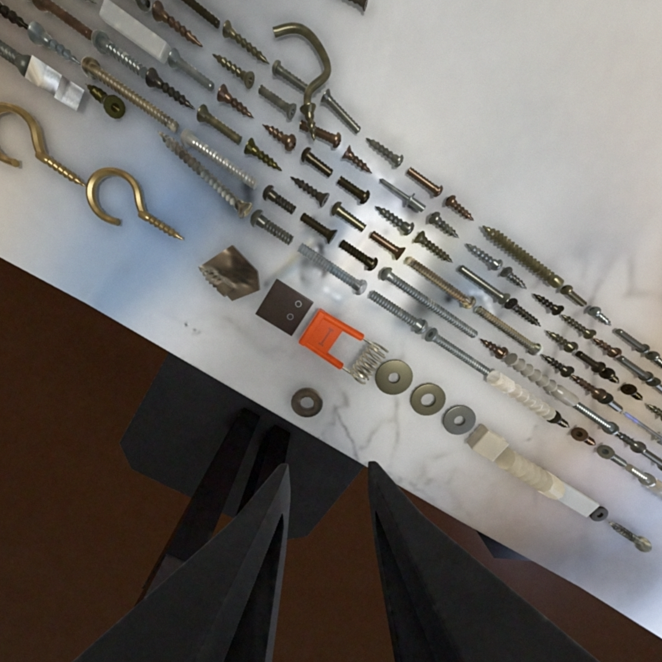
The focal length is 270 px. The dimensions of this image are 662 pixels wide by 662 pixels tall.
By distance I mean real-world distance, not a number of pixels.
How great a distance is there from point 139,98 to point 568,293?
0.216 m

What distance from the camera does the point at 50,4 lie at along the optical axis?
0.095m

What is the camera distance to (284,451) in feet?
2.159

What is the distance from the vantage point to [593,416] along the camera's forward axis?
15.6cm

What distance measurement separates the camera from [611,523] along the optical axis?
18.3 cm

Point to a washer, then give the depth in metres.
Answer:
[310, 392], 0.150 metres

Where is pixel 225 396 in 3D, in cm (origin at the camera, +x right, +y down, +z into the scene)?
(-28.0, 16.4, 69.5)

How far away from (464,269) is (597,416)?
4.64 inches

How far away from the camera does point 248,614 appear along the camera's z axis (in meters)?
0.072

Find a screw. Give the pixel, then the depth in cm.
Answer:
[195, 143], 11.0 cm

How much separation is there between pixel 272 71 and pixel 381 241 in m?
0.083

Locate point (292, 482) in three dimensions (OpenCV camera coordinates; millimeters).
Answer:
(-115, 421, 778)

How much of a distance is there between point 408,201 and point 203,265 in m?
0.102

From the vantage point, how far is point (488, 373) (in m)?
0.147

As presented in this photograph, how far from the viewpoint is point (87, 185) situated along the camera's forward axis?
0.115m

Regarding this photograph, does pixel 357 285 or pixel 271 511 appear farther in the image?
pixel 357 285

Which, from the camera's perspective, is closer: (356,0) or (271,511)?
(271,511)

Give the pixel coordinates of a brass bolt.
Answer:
[467,300]

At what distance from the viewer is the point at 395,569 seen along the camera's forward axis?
0.257ft

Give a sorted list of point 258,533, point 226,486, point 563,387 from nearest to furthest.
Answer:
point 258,533 → point 563,387 → point 226,486
